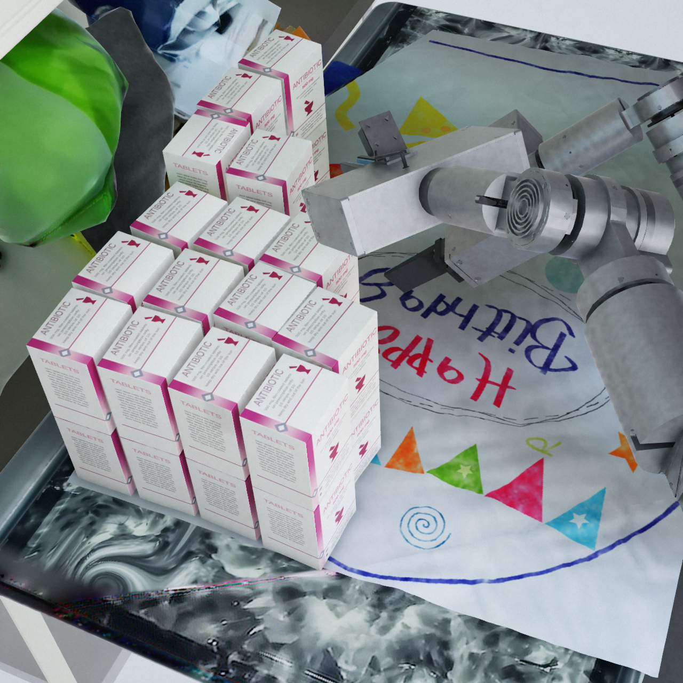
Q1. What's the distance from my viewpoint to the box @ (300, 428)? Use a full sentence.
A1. From the lens, the box @ (300, 428) is about 32.3 in away.

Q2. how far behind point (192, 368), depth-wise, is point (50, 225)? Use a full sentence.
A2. Along the depth axis, point (50, 225) lies beyond point (192, 368) by 7.4 in.

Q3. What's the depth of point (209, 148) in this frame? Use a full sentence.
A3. The distance between the lens and point (209, 148) is 40.9 in.

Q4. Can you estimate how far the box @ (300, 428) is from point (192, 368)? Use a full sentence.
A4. Point (192, 368) and the box @ (300, 428) sit about 4.1 in from each other.

